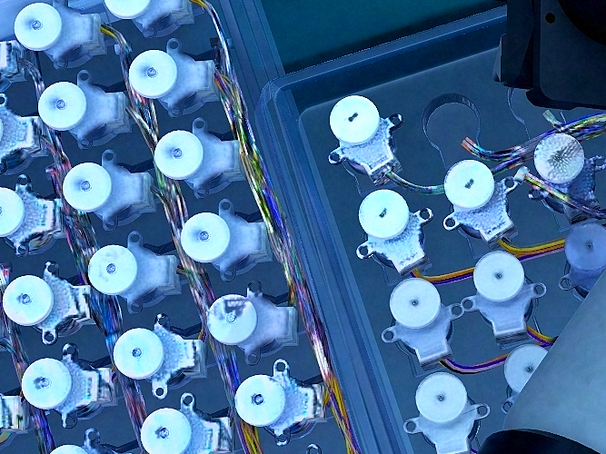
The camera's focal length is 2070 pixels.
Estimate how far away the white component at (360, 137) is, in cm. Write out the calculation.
Actual size ≈ 3.2 cm
Opposite edges: (329, 122), (395, 154)
Size in pixels = √((395 - 329)² + (154 - 122)²) = 73 px
Depth = focal length · actual size / size in pixels = 2070 · 3.2 / 73 = 90.7 cm
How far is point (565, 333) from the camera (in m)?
0.59
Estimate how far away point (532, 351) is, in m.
0.88
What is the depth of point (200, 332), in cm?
90.9
